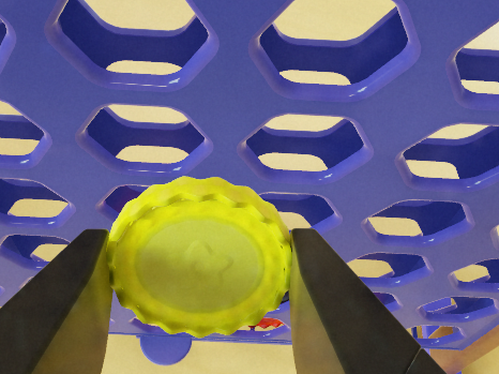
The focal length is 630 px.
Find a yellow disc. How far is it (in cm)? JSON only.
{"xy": [214, 262], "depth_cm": 10.6}
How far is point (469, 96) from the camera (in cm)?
12.0
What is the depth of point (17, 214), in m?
0.337
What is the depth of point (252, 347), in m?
0.310
